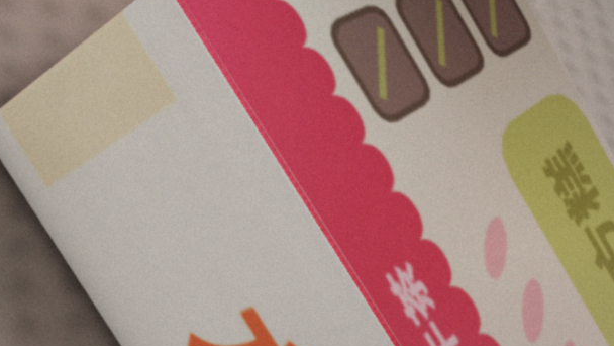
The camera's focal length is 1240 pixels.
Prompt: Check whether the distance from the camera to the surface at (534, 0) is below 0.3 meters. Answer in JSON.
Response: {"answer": false}

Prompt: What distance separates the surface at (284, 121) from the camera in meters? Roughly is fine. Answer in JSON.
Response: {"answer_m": 0.21}

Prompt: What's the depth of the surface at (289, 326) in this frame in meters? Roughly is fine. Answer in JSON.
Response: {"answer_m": 0.22}

